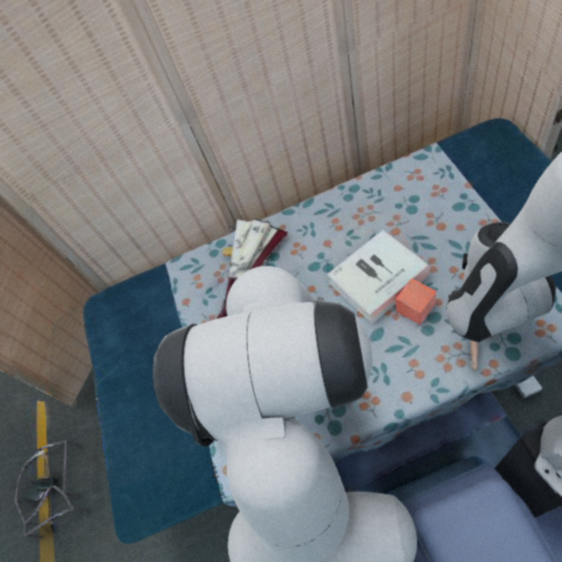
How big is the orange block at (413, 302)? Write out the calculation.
Physical size: about 9.3 cm
Endpoints: (406, 317), (424, 285)
Size in the image = sqrt((424 - 406)^2 + (317 - 285)^2) = 37 px
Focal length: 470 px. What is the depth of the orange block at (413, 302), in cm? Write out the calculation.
Distance from the camera = focal length * physical size / size in the image = 470 * 9.3 / 37 = 118.1 cm
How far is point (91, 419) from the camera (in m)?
2.048
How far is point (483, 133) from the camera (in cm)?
142.9
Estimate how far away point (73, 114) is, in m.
1.099
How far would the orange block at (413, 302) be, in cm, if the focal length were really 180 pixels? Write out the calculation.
Distance from the camera = focal length * physical size / size in the image = 180 * 9.3 / 37 = 45.2 cm
